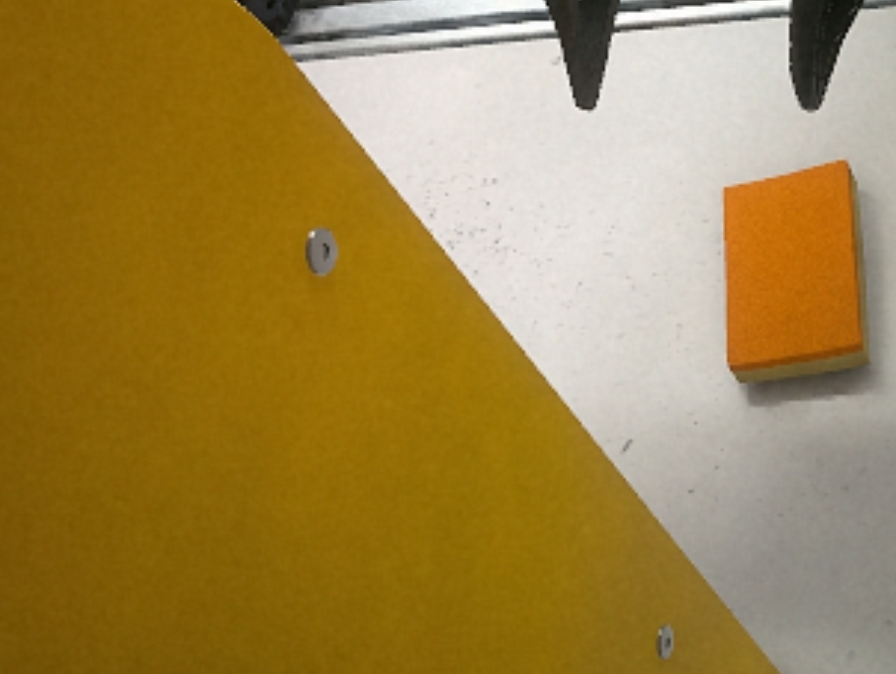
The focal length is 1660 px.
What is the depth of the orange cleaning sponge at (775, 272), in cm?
85.4
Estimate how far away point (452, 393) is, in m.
0.493
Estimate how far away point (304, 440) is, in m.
0.430
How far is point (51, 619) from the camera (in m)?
0.353
